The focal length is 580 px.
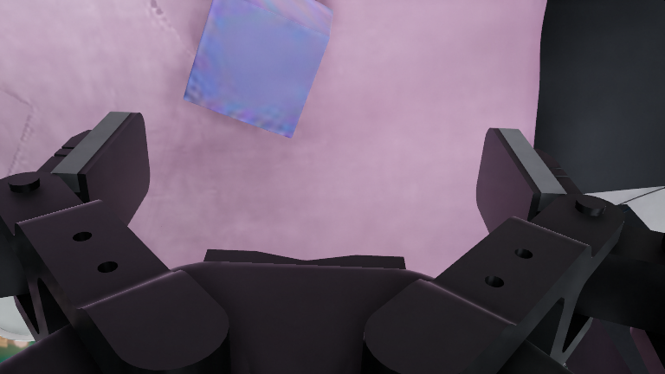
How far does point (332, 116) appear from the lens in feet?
1.402

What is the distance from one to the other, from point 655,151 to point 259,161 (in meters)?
0.887

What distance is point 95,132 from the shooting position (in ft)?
0.420

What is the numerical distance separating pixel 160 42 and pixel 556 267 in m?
0.372

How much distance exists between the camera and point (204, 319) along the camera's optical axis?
0.063m

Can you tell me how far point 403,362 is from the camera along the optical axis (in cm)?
5.9

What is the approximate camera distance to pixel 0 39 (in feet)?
1.312

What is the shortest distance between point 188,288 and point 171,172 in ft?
1.298

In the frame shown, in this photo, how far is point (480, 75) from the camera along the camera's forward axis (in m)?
0.414

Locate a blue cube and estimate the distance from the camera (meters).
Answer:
[266,54], 0.328 meters

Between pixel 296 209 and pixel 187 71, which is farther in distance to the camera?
pixel 296 209

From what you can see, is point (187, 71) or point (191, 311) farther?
point (187, 71)

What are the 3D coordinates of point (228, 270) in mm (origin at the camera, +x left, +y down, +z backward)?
(15, 12, -85)

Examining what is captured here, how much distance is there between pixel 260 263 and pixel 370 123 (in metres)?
0.349

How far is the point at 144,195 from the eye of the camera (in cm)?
14.8

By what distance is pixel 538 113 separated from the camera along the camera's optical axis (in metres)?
1.022

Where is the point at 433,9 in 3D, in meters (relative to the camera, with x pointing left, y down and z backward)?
(-0.068, -0.119, -0.392)

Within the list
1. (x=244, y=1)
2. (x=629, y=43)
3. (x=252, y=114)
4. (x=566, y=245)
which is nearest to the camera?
(x=566, y=245)
